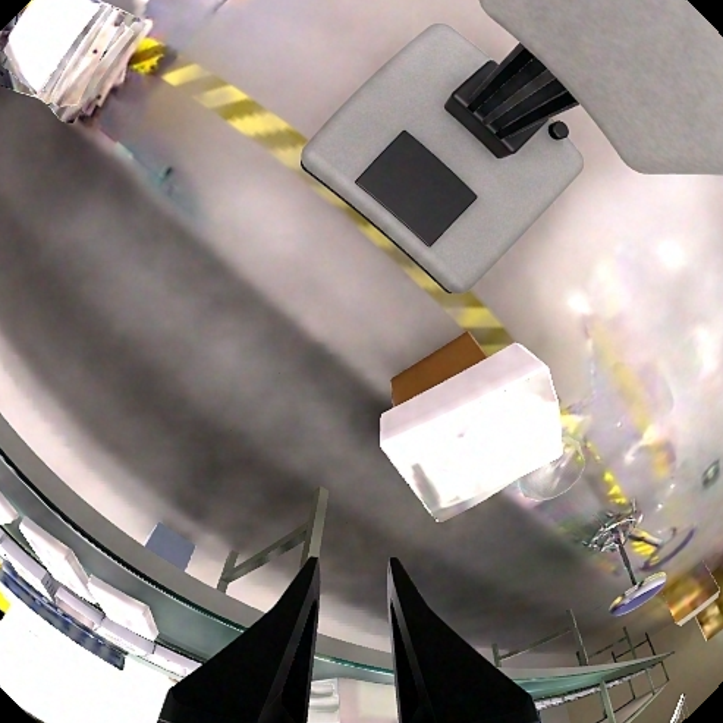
the surface at x=550, y=402 ↔ the stool located at x=624, y=606 distance: 128.2 centimeters
depth of the white blocky container located at x=474, y=409: 60.9 centimeters
the surface at x=110, y=631 or the stool located at x=624, y=606 farther away: The stool located at x=624, y=606
viewer distance to the surface at x=424, y=440: 64.6 centimeters
